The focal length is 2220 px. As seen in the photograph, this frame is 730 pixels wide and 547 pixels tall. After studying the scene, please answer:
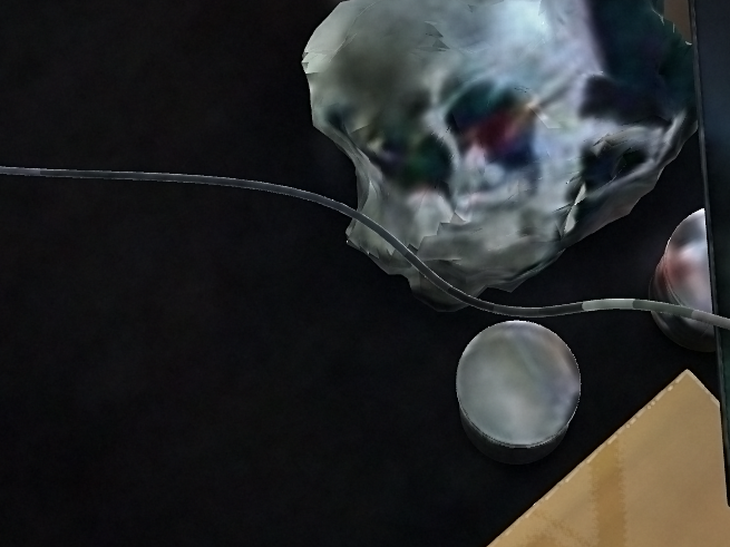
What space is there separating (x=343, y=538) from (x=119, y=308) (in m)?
0.312

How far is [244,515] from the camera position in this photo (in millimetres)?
2101

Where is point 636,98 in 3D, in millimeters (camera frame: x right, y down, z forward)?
(233, -150, 1897)

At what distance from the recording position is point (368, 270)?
2144 mm

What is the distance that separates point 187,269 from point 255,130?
15.3 cm

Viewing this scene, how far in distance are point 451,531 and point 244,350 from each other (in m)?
0.264

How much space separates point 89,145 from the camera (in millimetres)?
2182

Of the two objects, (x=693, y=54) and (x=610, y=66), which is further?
(x=610, y=66)

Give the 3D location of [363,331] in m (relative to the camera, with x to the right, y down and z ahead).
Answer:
(-0.001, 0.056, 2.132)

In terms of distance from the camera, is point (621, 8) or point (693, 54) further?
point (621, 8)

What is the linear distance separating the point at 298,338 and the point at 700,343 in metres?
0.382

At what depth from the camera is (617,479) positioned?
4.236ft

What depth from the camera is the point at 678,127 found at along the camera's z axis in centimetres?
193.0

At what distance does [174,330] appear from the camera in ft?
7.021

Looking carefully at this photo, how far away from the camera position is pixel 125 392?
6.986 feet

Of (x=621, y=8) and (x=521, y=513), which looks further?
(x=521, y=513)

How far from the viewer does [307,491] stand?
82.78 inches
